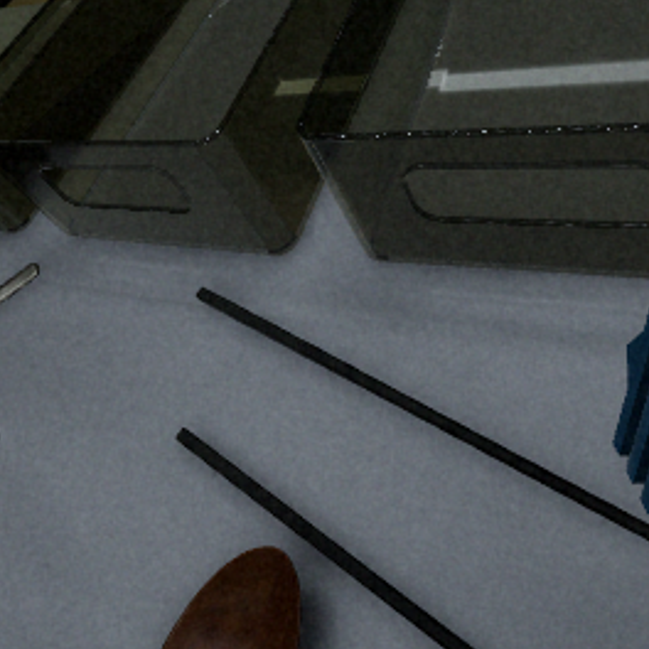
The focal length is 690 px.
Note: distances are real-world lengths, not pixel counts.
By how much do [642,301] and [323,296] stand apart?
123mm

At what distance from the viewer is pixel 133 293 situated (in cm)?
33.9

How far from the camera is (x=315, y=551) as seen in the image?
24.2cm

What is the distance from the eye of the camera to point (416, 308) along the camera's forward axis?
274 mm

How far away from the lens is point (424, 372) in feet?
0.85

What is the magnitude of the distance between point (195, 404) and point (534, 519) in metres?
0.14

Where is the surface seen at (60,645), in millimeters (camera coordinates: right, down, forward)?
(-91, 107, 259)

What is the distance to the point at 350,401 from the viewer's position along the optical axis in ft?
0.87

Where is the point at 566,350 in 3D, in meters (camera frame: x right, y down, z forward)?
(0.083, 0.006, 0.242)

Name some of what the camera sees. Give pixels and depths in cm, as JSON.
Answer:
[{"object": "brown wooden spoon", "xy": [259, 635], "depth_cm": 23.1}, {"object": "black chopstick", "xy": [384, 588], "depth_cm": 22.3}, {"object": "smoky plastic basket", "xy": [197, 1], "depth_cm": 44.0}]

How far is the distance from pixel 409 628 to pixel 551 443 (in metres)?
0.07

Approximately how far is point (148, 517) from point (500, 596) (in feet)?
0.42

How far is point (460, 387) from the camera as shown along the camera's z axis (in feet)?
0.82

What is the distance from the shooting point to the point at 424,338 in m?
0.27

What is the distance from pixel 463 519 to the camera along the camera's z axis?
0.750ft
